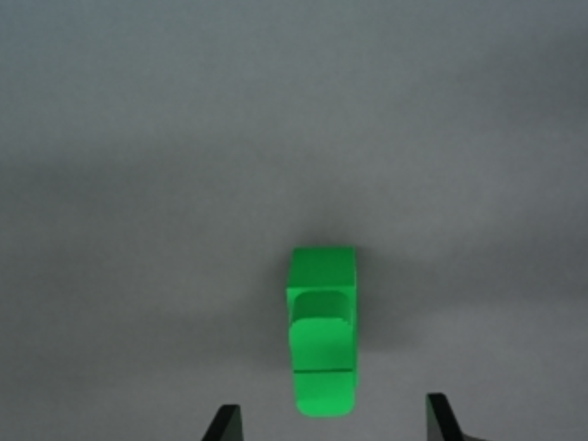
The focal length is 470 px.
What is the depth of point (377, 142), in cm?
21.4
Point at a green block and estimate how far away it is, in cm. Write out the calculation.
Location: (319, 294)
Opposite edges: (320, 247), (323, 416)
Apparent span = √((323 - 320)² + (416 - 247)²) = 169 px
Physical span ≈ 8.1 cm
Distance from the camera = focal length · physical span / apparent span = 470 · 8.1 / 169 = 22.5 cm
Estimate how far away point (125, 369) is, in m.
0.281
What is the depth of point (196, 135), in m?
0.211
